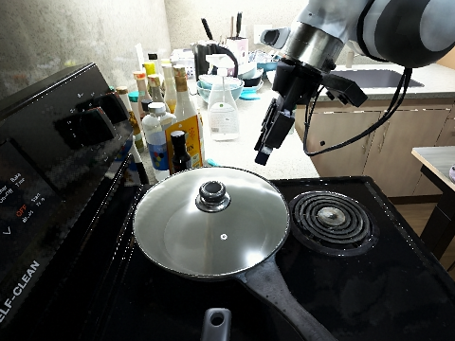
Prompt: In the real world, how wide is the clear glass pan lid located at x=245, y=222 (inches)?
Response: 10.2 inches.

